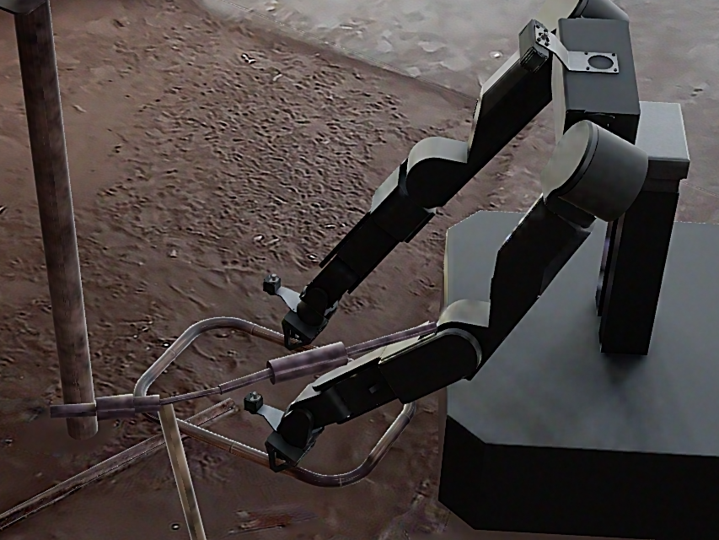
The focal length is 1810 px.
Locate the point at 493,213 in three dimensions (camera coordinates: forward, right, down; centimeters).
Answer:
(337.0, 25.0, -10.4)

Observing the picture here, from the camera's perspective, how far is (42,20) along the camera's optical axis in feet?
8.770

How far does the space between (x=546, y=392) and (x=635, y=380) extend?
156 mm

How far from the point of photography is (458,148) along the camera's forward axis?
3124 millimetres

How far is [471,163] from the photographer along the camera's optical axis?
121.13 inches

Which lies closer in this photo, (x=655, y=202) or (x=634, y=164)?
(x=634, y=164)

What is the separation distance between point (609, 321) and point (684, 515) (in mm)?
344

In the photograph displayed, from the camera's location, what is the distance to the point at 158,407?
6.948 feet

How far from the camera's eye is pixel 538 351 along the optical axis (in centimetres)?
308.7

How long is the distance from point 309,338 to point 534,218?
0.717 m

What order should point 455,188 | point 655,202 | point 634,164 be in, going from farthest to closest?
point 455,188, point 655,202, point 634,164

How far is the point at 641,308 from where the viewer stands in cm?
302.4

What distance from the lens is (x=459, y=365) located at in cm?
281.7

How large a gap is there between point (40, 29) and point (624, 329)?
43.08 inches

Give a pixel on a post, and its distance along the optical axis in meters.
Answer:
(63,262), 2.968 meters

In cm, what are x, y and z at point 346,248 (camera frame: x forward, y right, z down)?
(319.5, -2.2, -3.8)

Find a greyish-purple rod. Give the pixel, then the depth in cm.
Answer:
[307,364], 217.4 cm

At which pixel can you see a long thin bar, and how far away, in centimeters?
[57,491], 311.4 centimeters

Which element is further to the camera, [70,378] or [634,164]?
[70,378]

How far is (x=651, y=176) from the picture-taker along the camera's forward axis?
2.839 metres
